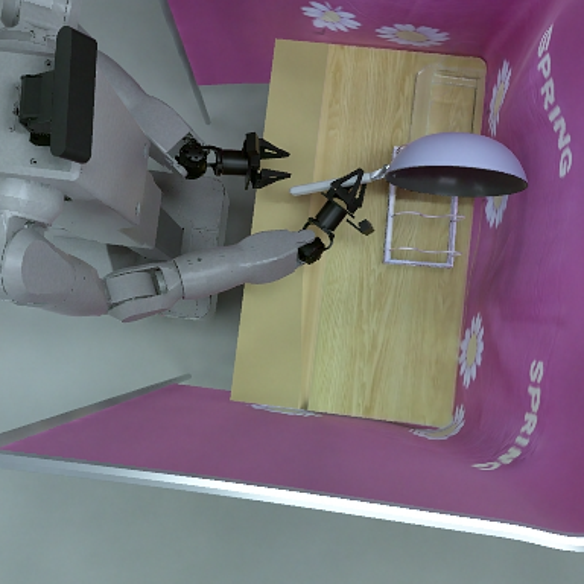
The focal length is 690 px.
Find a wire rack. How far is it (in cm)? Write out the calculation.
Pixel: (450, 234)
Edge pixels: (386, 224), (456, 230)
Apparent size = sqrt((456 - 386)^2 + (230 - 224)^2) = 70 px
Actual size ≈ 19.0 cm
Depth = focal length * actual size / apparent size = 690 * 19.0 / 70 = 187.3 cm
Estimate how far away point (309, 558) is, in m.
2.56
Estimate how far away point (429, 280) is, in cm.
190.0
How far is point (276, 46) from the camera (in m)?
1.94
